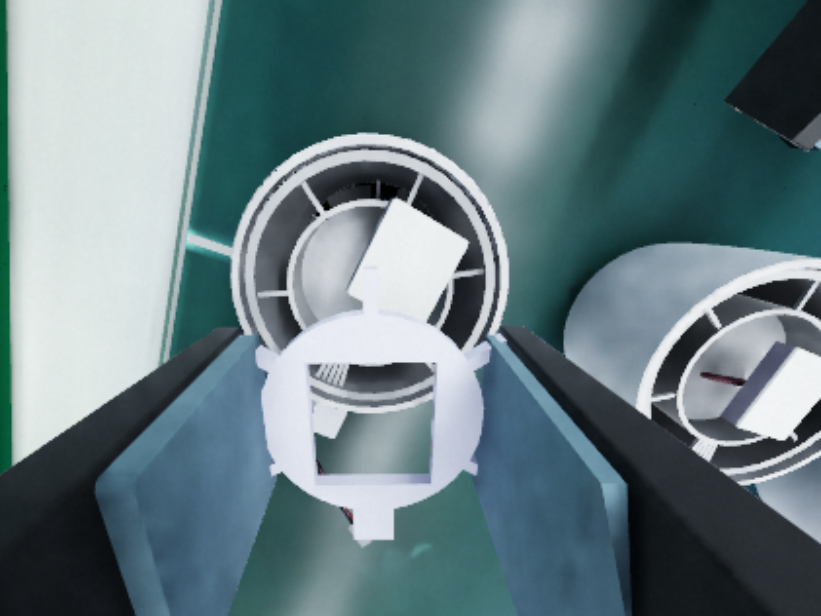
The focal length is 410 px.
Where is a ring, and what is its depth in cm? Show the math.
Position in the image: (285, 410)
Edge pixels: (284, 475), (453, 343)
Size in the image = √((453 − 284)² + (475 − 343)²) = 214 px
Physical size ≈ 3.7 cm
Depth = focal length × physical size / size in the image = 410 × 3.7 / 214 = 7.1 cm
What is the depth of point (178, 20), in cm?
11.5
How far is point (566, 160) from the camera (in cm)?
13.0
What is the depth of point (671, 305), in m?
0.100
